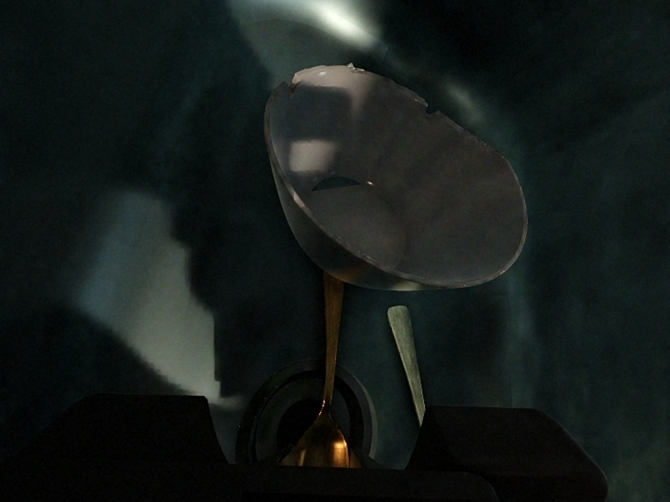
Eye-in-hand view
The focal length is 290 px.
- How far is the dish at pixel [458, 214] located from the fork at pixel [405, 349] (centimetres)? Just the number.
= 10.8
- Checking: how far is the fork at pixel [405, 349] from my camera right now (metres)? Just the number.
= 0.216
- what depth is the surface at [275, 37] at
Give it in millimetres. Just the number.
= 244
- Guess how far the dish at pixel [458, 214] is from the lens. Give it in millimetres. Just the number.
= 209
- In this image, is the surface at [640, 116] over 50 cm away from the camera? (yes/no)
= No
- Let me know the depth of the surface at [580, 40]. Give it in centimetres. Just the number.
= 23.8
